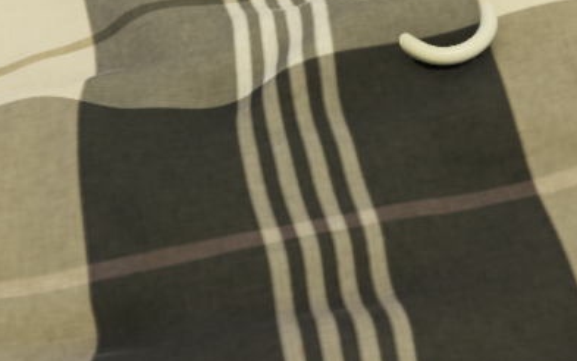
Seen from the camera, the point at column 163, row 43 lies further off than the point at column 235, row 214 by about 0.057m.
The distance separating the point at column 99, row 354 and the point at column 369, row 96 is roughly 0.139m.
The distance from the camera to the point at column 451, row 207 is 0.347m.
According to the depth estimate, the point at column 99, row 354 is 0.317m from the camera.
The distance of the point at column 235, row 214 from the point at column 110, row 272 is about 0.046m.
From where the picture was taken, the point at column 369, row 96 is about 0.372m away.
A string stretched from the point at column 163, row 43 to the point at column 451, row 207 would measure 0.134m.
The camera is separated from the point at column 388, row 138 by 0.358m.
